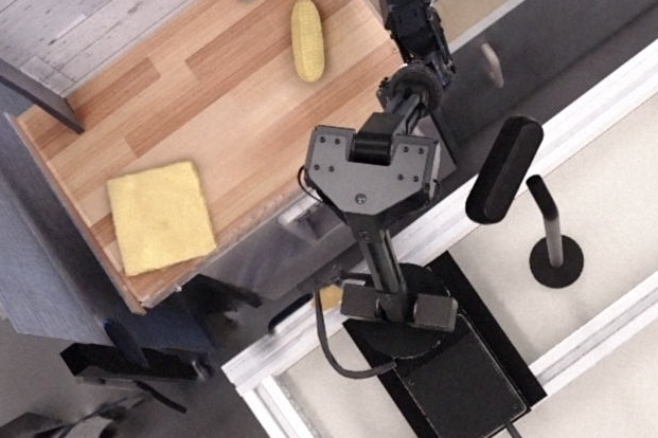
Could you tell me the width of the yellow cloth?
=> 0.11 metres.
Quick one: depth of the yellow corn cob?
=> 1.36 metres.
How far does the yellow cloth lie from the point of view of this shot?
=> 1.39 metres.
